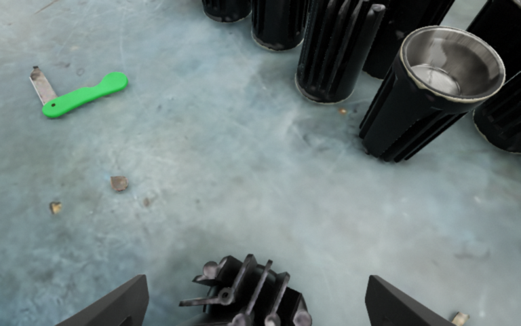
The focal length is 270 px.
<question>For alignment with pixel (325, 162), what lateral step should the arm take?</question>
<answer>4.8 cm to the right</answer>
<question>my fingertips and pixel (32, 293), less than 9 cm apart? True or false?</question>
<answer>false</answer>
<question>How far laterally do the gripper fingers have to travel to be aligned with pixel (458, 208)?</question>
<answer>13.3 cm to the right</answer>
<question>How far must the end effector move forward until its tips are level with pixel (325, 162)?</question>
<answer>9.5 cm</answer>
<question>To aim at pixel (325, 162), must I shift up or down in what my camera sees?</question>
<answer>up</answer>
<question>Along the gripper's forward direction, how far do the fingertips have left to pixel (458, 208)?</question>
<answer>7.2 cm</answer>
